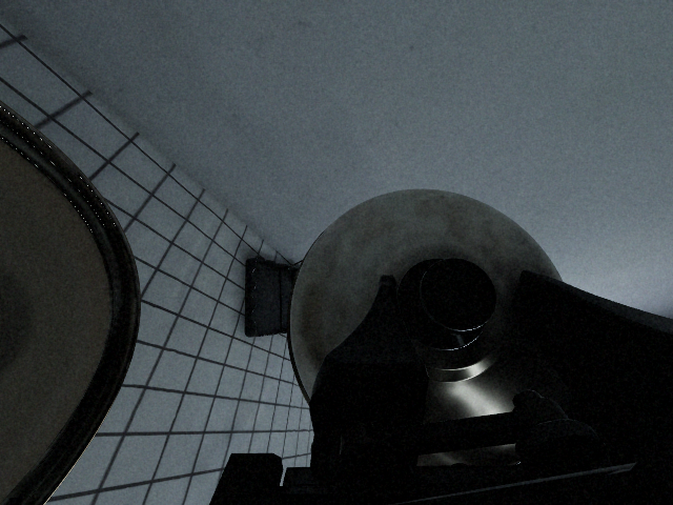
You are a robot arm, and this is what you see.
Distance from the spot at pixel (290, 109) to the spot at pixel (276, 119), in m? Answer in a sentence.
The spot at pixel (290, 109) lies at a distance from the spot at pixel (276, 119) of about 0.022 m.

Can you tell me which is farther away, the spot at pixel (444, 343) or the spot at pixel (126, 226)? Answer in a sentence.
Between the spot at pixel (444, 343) and the spot at pixel (126, 226), the one lying at greater depth is the spot at pixel (126, 226).

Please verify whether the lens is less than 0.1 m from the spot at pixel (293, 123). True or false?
False.

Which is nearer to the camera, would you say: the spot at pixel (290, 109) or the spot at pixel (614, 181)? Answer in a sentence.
Of the spot at pixel (614, 181) and the spot at pixel (290, 109), the one nearer the lens is the spot at pixel (290, 109).

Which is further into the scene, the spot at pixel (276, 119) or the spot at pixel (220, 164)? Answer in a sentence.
When the spot at pixel (276, 119) and the spot at pixel (220, 164) are compared by camera distance, the farther is the spot at pixel (220, 164).

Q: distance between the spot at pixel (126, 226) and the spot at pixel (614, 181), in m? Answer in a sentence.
In the real scene, the spot at pixel (126, 226) and the spot at pixel (614, 181) are separated by 0.658 m, point to point.

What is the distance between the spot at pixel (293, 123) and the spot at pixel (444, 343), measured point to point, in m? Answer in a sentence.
The real-world distance between the spot at pixel (293, 123) and the spot at pixel (444, 343) is approximately 0.281 m.

